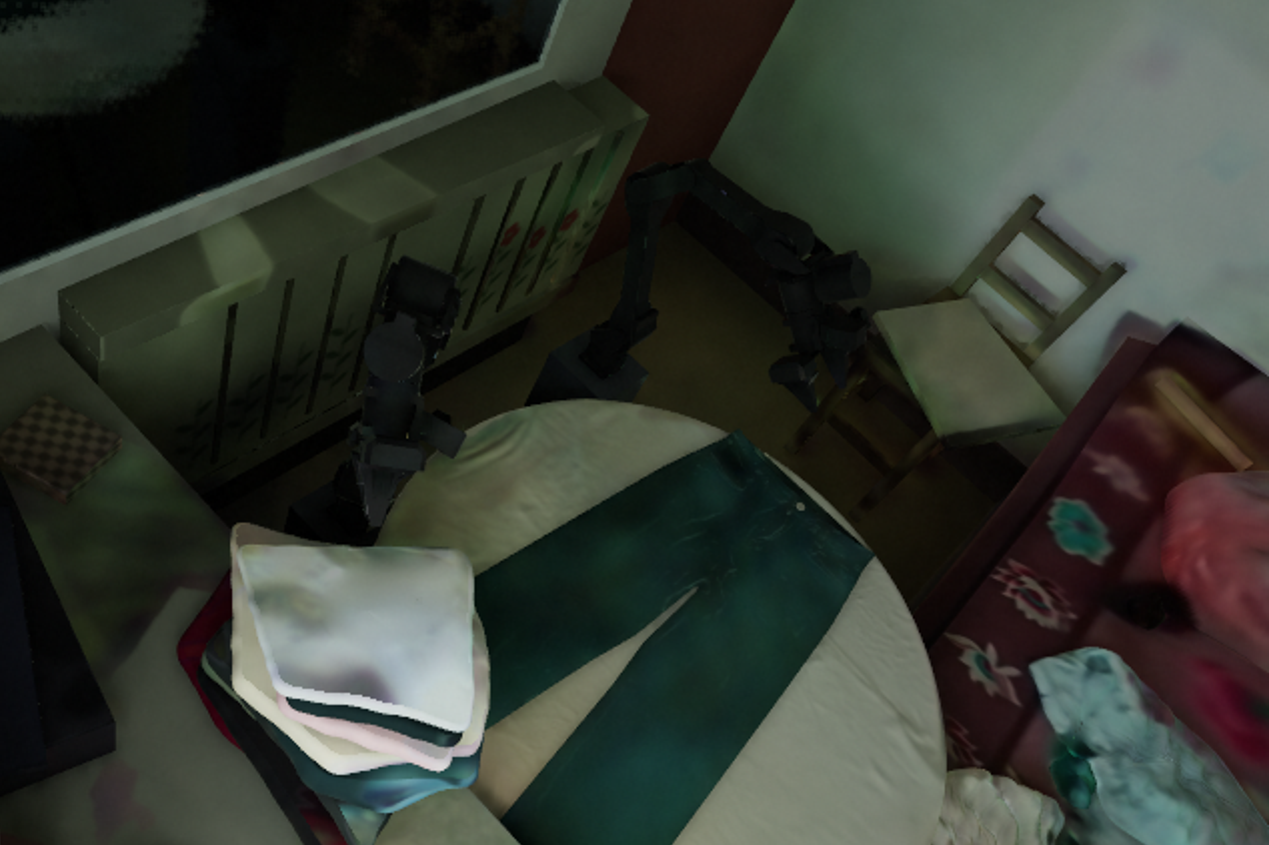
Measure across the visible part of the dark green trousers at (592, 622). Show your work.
Real size ~ 46.1 cm
Opposite edges: (505, 558), (748, 738)
Size in pixels = sqrt((748 - 505)**2 + (738 - 558)**2) = 302 px
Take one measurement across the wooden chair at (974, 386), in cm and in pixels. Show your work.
Real size ~ 44.2 cm
Opposite edges: (914, 306), (1014, 438)
Size in pixels = sqrt((1014 - 914)**2 + (438 - 306)**2) = 166 px
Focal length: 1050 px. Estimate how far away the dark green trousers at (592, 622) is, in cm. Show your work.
Depth = focal length * real size / size in pixels = 1050 * 46.1 / 302 = 160.3 cm
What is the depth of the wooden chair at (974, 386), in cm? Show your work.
Depth = focal length * real size / size in pixels = 1050 * 44.2 / 166 = 279.6 cm
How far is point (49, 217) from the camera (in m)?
1.361
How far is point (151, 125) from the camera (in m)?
1.376
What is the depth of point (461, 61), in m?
1.807
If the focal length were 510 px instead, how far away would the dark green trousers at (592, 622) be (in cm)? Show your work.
Depth = focal length * real size / size in pixels = 510 * 46.1 / 302 = 77.9 cm
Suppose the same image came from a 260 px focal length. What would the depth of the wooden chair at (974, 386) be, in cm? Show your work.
Depth = focal length * real size / size in pixels = 260 * 44.2 / 166 = 69.2 cm
